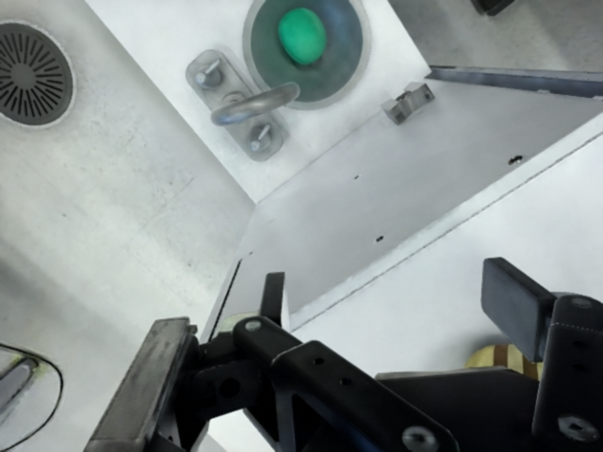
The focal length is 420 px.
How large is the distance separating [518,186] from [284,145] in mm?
410

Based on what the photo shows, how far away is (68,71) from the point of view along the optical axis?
3.241 feet

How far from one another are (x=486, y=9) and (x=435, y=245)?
0.878 metres

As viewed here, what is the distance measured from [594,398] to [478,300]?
0.573 feet

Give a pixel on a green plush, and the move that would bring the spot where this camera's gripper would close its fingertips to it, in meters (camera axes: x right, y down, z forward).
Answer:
[310, 47], offset (-0.019, -0.253, 0.380)

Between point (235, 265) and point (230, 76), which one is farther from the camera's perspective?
point (230, 76)

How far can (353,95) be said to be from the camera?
567mm

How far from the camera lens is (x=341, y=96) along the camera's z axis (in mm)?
565

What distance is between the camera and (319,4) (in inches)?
22.26

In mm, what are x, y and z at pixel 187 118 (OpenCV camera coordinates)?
(-157, -149, 584)

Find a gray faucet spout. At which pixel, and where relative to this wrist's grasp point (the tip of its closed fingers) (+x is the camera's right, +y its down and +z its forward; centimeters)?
(222, 119), offset (-11.0, -12.9, 25.9)

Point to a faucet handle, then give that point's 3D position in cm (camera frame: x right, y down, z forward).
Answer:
(204, 78), at (-11.5, -17.5, 50.2)

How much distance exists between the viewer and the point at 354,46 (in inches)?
22.38

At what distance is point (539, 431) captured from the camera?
0.070 meters

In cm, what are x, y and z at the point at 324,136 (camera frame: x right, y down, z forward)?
(3.2, -12.5, 58.8)

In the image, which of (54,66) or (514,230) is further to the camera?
(54,66)

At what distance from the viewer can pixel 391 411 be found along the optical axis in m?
0.074

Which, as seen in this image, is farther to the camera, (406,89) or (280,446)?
(406,89)

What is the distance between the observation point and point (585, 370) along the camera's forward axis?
8.2cm

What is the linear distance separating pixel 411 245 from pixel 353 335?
0.066m
